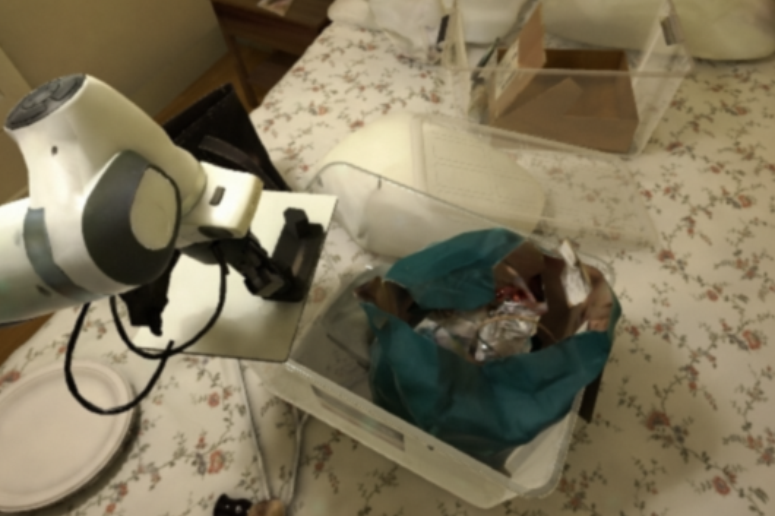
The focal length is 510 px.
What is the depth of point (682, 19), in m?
1.449
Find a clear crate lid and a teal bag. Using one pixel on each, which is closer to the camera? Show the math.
Clear crate lid: pixel (535, 181), depth ≈ 109.9 cm
Teal bag: pixel (506, 357), depth ≈ 66.8 cm
Compare the depths: 66.8 < 109.9
Closer to the camera: teal bag
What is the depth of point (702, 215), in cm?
113.1
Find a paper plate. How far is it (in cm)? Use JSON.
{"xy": [27, 420], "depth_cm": 87.8}
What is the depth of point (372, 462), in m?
0.857
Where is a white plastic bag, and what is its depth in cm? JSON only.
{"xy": [414, 16], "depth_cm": 140.1}
